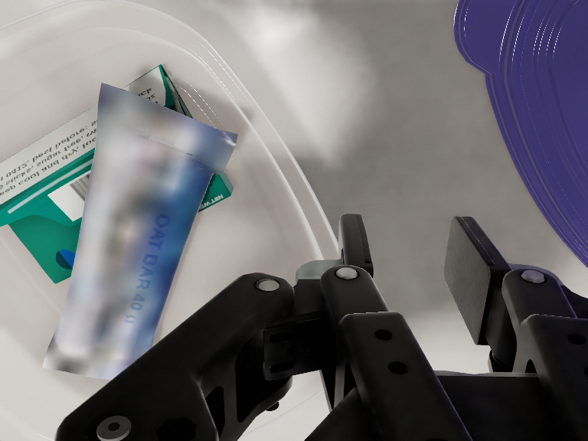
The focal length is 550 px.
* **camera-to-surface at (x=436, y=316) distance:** 256 millimeters.
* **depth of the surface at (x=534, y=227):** 238 millimeters.
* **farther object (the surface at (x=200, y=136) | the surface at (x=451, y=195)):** The surface at (x=451, y=195).
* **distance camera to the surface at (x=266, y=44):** 211 millimeters.
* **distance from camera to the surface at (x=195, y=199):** 204 millimeters.
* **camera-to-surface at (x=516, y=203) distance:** 234 millimeters.
